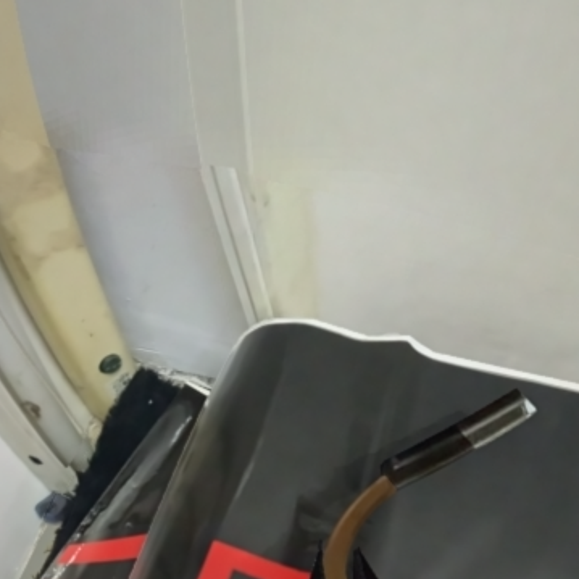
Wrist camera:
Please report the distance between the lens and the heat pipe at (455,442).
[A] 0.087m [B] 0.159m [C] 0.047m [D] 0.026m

[B]

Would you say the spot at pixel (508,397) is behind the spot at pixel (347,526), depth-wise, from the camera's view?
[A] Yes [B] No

[A]

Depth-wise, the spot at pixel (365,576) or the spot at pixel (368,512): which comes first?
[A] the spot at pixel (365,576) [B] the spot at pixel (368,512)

[A]

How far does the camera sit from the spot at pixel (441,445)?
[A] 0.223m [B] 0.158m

[B]

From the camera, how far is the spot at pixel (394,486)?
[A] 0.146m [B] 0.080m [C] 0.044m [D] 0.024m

[A]

